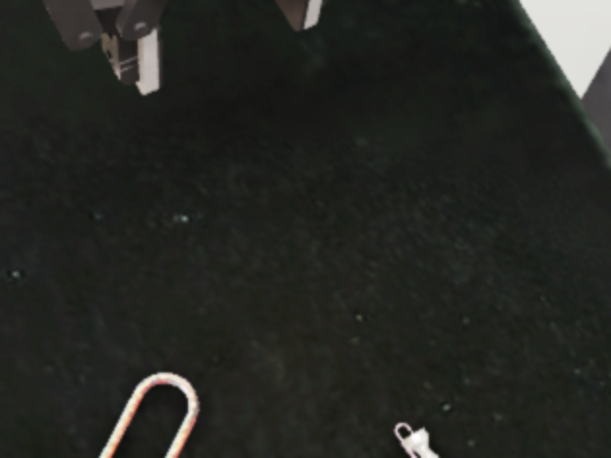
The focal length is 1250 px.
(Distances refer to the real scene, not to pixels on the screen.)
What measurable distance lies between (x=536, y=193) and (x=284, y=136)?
12.5 cm

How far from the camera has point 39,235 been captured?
589mm

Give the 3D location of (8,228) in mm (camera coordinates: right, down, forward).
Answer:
(-143, 0, 589)

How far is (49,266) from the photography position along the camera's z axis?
1.912ft

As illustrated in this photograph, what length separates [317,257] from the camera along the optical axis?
23.62 inches

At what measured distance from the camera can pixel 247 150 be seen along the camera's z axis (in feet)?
2.039

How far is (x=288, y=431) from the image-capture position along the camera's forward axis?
0.561 m

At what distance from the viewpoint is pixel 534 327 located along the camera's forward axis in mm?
596

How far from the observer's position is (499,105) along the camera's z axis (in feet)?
2.125

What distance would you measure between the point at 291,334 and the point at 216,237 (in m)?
0.060

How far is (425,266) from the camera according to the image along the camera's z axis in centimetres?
60.4

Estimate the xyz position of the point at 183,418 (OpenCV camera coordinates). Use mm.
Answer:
(-55, 85, 558)

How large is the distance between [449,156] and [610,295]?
3.95 inches

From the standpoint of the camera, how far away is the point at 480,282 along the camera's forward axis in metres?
0.603

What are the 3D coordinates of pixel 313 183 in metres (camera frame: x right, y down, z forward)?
(0.003, -0.022, 0.617)
